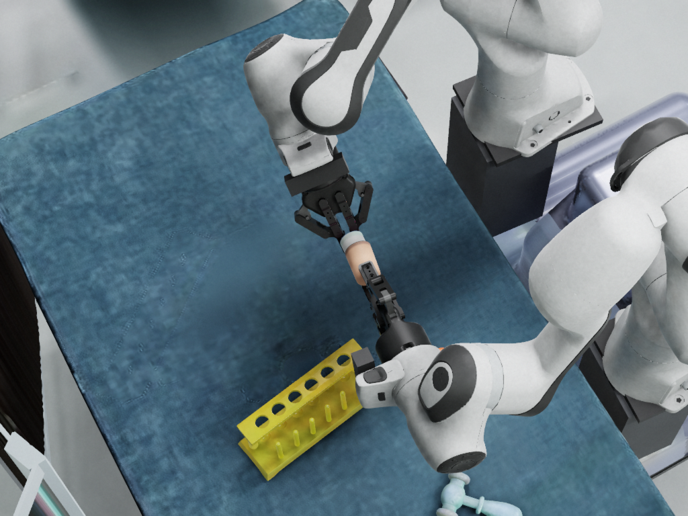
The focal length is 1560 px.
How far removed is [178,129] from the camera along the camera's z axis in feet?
8.851

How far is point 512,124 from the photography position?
2.594m

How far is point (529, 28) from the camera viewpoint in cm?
233.8

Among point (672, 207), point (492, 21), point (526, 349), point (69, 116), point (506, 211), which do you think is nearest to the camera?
point (672, 207)

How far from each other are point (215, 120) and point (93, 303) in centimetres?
39.0

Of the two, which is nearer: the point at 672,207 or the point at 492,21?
the point at 672,207

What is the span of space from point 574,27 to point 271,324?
68.2 cm

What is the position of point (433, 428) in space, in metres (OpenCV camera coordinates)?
(0.119, 0.228, 2.084)

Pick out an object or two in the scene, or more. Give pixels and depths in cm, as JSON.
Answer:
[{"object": "yellow test tube rack", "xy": [272, 456], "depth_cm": 243.7}]

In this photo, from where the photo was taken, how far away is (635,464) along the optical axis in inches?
95.87

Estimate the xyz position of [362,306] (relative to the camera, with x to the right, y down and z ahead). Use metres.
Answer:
(0.030, 0.080, 2.553)

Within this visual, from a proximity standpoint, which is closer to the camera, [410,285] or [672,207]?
[672,207]

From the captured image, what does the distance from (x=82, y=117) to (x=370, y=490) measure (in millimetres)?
830

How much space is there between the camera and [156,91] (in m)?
2.729

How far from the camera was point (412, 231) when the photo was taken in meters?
2.605

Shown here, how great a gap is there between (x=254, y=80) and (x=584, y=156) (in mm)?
1007

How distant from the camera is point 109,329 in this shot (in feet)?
8.352

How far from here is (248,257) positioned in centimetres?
259.4
